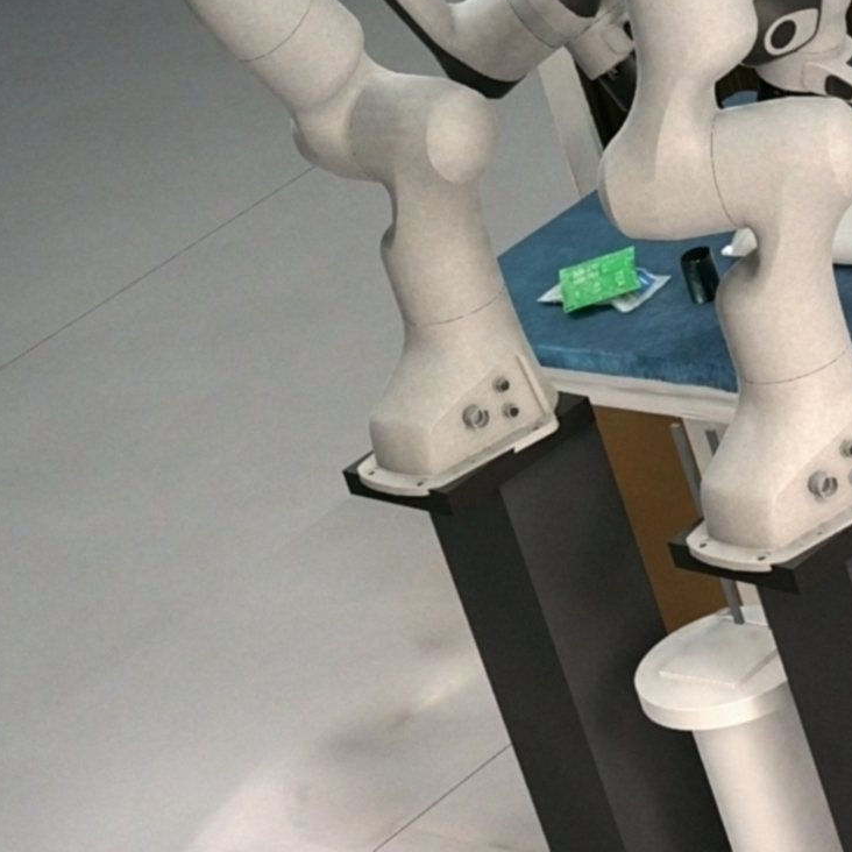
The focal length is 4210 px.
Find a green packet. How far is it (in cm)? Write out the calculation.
Pixel: (583, 278)
Opposite edges: (561, 291), (635, 267)
Size in pixels = √((635 − 561)² + (291 − 267)²) = 78 px
Actual size ≈ 8.5 cm
Distance = focal length × actual size / size in pixels = 4210 × 8.5 / 78 = 458.8 cm
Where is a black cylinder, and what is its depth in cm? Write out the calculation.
Pixel: (698, 269)
Opposite edges: (692, 247), (709, 301)
Size in pixels = √((709 − 692)² + (301 − 247)²) = 57 px
Actual size ≈ 6.1 cm
Distance = focal length × actual size / size in pixels = 4210 × 6.1 / 57 = 450.5 cm
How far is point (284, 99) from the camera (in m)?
4.101
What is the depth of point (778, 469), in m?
3.838
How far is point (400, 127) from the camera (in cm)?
410.3
